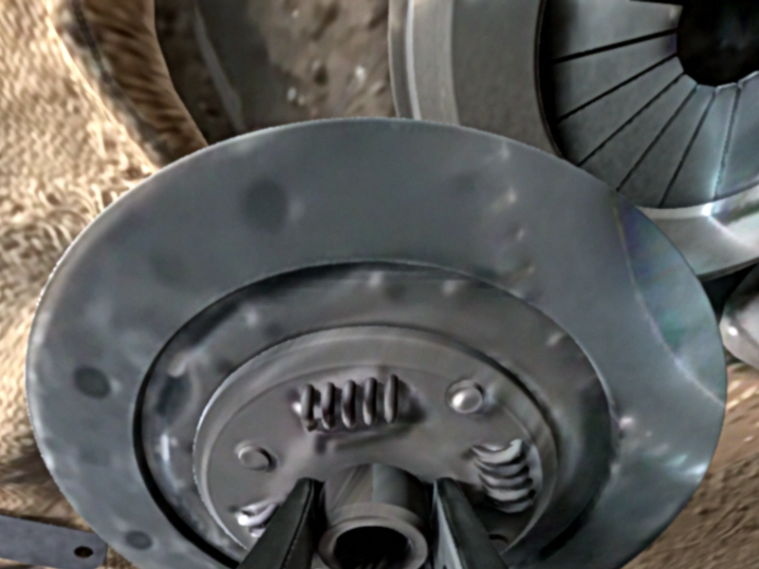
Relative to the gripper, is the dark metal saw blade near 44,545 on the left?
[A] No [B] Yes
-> B
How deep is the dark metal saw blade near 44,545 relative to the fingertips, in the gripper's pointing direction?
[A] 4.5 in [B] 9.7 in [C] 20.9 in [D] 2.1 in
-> D
